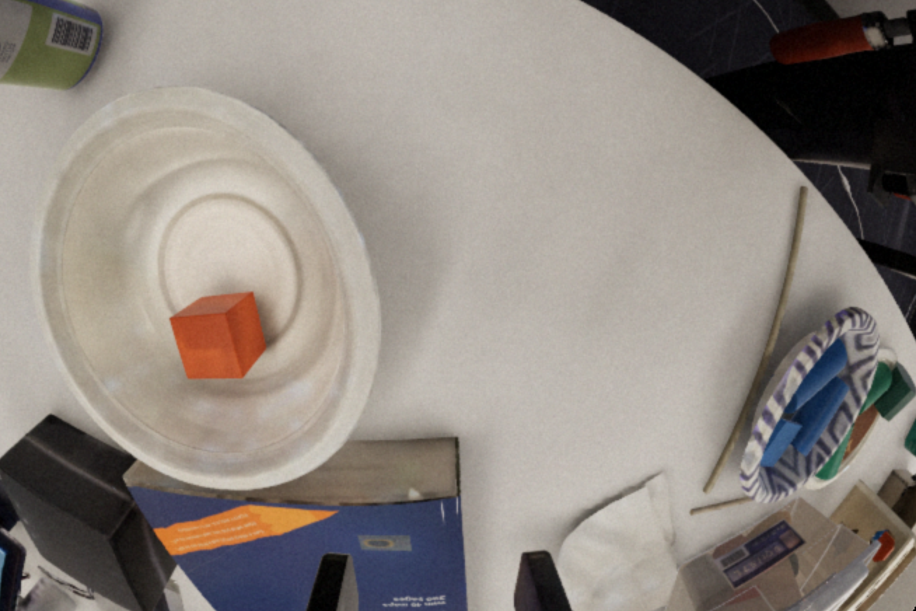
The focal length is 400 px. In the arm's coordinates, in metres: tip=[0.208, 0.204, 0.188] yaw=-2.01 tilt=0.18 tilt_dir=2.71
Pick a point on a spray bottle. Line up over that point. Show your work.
Spray bottle: at (52, 38)
Spot straight below the gripper: (430, 375)
Offset right in the image ≈ -0.172 m
Offset up in the image ≈ 0.176 m
Image right, in the arm's axes = (cos(yaw), sin(yaw)) = (cos(-2.01), sin(-2.01)) = (-0.425, -0.905)
Image up, in the arm's axes = (-sin(yaw), cos(yaw)) = (0.905, -0.425)
Move = offset right × image right + offset up × image up = -0.172 × (-0.425, -0.905) + 0.176 × (0.905, -0.425) = (0.232, 0.081) m
New position = tip + move = (0.208, 0.204) + (0.232, 0.081) = (0.440, 0.285) m
Distance to move = √(0.232² + 0.081²) = 0.246 m
Lined up before moving (within 0.02 m)? 0.246 ≥ 0.02, so no
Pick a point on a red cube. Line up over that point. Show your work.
Red cube: at (223, 327)
Spot straight below the gripper: (430, 375)
Offset right in the image ≈ -0.082 m
Offset up in the image ≈ 0.039 m
Image right, in the arm's axes = (cos(yaw), sin(yaw)) = (cos(-2.01), sin(-2.01)) = (-0.425, -0.905)
Image up, in the arm's axes = (-sin(yaw), cos(yaw)) = (0.905, -0.425)
Move = offset right × image right + offset up × image up = -0.082 × (-0.425, -0.905) + 0.039 × (0.905, -0.425) = (0.070, 0.058) m
New position = tip + move = (0.208, 0.204) + (0.070, 0.058) = (0.278, 0.262) m
Distance to move = √(0.070² + 0.058²) = 0.091 m
Lined up before moving (within 0.02 m)? 0.091 ≥ 0.02, so no
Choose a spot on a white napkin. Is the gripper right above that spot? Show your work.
White napkin: at (605, 561)
Spot straight below the gripper: (430, 375)
Offset right in the image ≈ 0.126 m
Offset up in the image ≈ -0.154 m
Image right, in the arm's axes = (cos(yaw), sin(yaw)) = (cos(-2.01), sin(-2.01)) = (-0.425, -0.905)
Image up, in the arm's axes = (-sin(yaw), cos(yaw)) = (0.905, -0.425)
Move = offset right × image right + offset up × image up = 0.126 × (-0.425, -0.905) + (-0.154) × (0.905, -0.425) = (-0.193, -0.049) m
New position = tip + move = (0.208, 0.204) + (-0.193, -0.049) = (0.015, 0.155) m
Distance to move = √((-0.193)² + (-0.049)²) = 0.199 m
Lined up (within 0.02 m)? 0.199 ≥ 0.02, so no
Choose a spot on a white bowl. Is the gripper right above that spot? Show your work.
White bowl: at (132, 244)
Spot straight below the gripper: (430, 375)
Offset right in the image ≈ -0.142 m
Offset up in the image ≈ 0.070 m
Image right, in the arm's axes = (cos(yaw), sin(yaw)) = (cos(-2.01), sin(-2.01)) = (-0.425, -0.905)
Image up, in the arm's axes = (-sin(yaw), cos(yaw)) = (0.905, -0.425)
Move = offset right × image right + offset up × image up = -0.142 × (-0.425, -0.905) + 0.070 × (0.905, -0.425) = (0.124, 0.099) m
New position = tip + move = (0.208, 0.204) + (0.124, 0.099) = (0.332, 0.303) m
Distance to move = √(0.124² + 0.099²) = 0.159 m
Lined up (within 0.02 m)? 0.159 ≥ 0.02, so no
